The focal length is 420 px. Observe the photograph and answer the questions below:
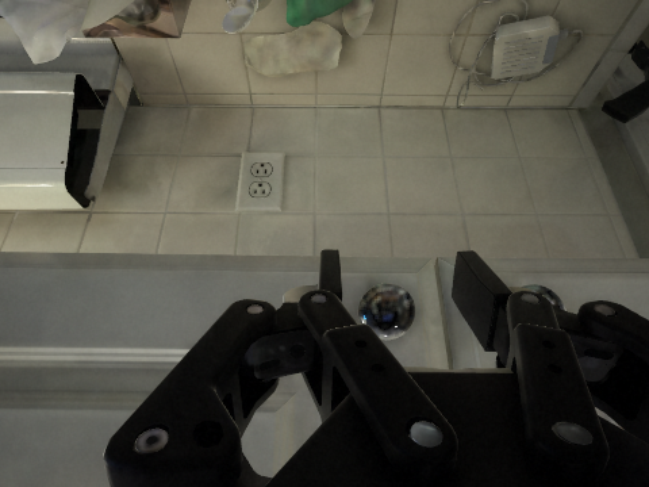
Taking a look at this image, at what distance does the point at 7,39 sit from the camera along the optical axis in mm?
642

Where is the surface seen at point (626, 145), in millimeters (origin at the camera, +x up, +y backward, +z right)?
(165, -712, 506)

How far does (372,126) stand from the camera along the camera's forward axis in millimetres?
720

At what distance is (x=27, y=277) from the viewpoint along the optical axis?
0.781ft

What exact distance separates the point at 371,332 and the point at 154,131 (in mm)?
707

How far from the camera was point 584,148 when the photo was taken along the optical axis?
2.305 ft

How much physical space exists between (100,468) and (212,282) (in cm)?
10.1

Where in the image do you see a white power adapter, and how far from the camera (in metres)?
(530, 50), 0.608 metres

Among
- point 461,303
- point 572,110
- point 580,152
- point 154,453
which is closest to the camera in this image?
point 154,453

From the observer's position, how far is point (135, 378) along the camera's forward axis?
215mm

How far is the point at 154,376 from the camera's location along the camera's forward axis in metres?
0.22

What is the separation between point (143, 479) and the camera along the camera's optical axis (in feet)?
0.23

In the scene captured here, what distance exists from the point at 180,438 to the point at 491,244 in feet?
1.96

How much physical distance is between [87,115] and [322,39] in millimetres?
426

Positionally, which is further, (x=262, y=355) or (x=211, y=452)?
(x=262, y=355)

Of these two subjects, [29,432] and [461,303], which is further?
[29,432]

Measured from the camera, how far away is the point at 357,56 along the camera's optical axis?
652 millimetres

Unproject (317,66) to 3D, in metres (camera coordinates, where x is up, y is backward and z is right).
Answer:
(0.266, -0.637, -0.012)
